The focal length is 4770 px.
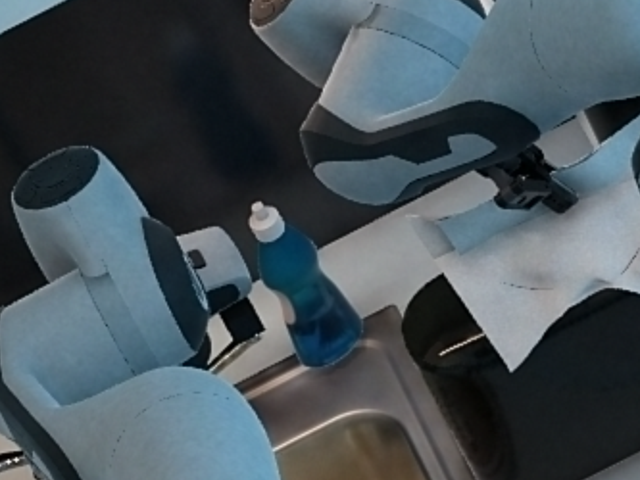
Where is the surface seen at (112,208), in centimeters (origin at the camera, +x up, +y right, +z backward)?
(2.3, -14.9, -342.4)

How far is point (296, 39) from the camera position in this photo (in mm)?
3573

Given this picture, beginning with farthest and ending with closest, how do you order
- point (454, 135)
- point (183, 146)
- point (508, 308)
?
point (183, 146) → point (508, 308) → point (454, 135)

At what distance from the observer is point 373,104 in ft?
11.479

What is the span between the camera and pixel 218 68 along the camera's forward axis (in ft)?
13.301

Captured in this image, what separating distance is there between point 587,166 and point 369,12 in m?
0.317

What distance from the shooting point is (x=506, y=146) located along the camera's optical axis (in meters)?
3.386

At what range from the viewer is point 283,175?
4153 mm

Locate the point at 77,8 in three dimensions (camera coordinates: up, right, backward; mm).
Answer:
(193, -202, -3968)

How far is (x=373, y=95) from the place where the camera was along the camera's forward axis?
3503 mm

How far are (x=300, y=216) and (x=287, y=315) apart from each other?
151 millimetres

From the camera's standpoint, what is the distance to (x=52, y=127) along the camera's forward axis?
13.255ft

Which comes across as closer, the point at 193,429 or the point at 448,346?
the point at 193,429

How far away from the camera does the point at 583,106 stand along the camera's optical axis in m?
3.355

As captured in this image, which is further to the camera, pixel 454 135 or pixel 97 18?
pixel 97 18

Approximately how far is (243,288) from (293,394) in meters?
0.583

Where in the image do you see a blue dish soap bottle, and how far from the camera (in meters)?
(318, 335), 4.078 meters

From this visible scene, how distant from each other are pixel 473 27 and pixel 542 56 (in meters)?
0.236
